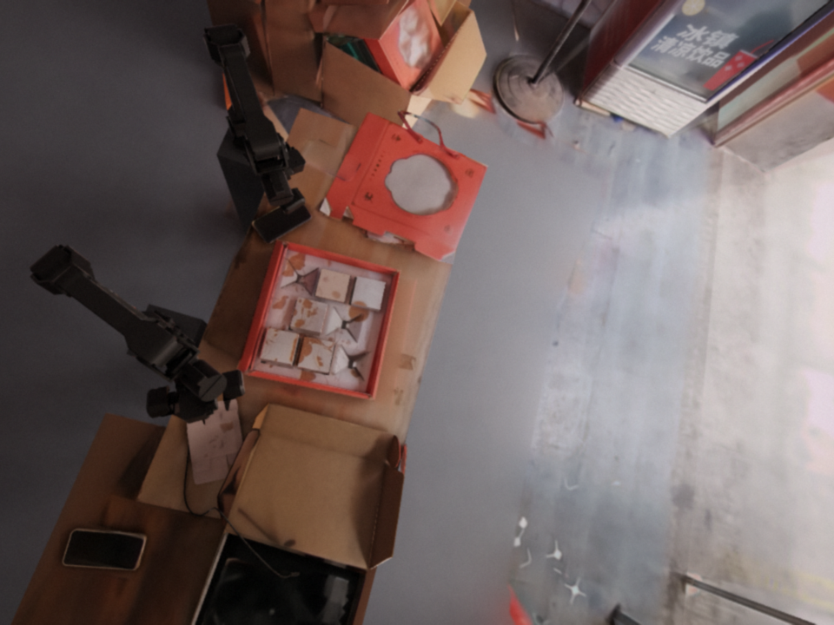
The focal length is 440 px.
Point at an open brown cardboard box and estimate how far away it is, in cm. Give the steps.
Location: (295, 503)
Opposite edges: (232, 464), (395, 541)
Apparent size = √((395 − 232)² + (541 − 464)²) = 180 px
True size ≈ 44.0 cm
Distance from the camera = focal length × true size ÷ apparent size = 440 × 44.0 ÷ 180 = 107.6 cm
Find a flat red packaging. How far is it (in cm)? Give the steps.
Location: (378, 167)
Opposite edges: (343, 162), (469, 214)
Apparent size = √((469 − 343)² + (214 − 162)²) = 136 px
True size ≈ 43.1 cm
Distance from the camera = focal length × true size ÷ apparent size = 440 × 43.1 ÷ 136 = 139.4 cm
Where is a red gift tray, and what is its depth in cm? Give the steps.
Location: (358, 338)
Opposite edges: (305, 387), (335, 253)
Apparent size = √((335 − 305)² + (387 − 253)²) = 137 px
True size ≈ 38.3 cm
Distance from the camera = focal length × true size ÷ apparent size = 440 × 38.3 ÷ 137 = 123.0 cm
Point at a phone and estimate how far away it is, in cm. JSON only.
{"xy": [89, 543], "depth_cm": 102.9}
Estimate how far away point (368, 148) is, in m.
1.416
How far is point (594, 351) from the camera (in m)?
2.282
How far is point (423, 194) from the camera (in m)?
1.414
